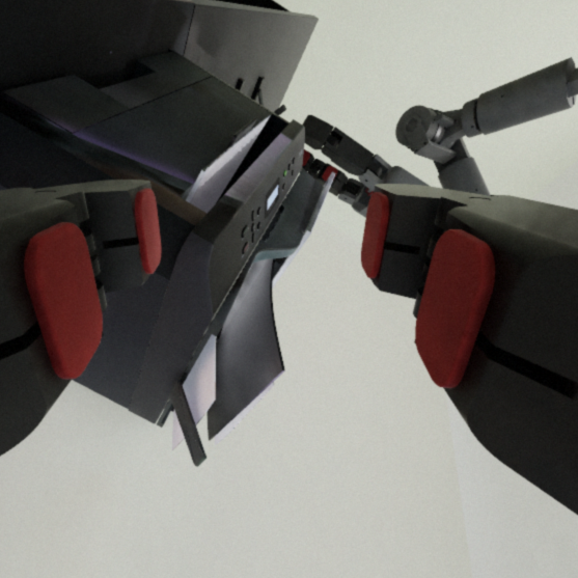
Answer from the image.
The camera's distance to the paper sheet @ (202,179) comes out to 310 mm.
The surface at (260,167) is at a depth of 384 mm.
As the crow flies, the paper sheet @ (202,179) to the surface at (260,167) is 95 mm.
Of the surface at (73,28) and the surface at (159,402), the camera is farther from the surface at (159,402).
In the real scene, the surface at (520,447) and the surface at (73,28) are separated by 452 mm, point to point.
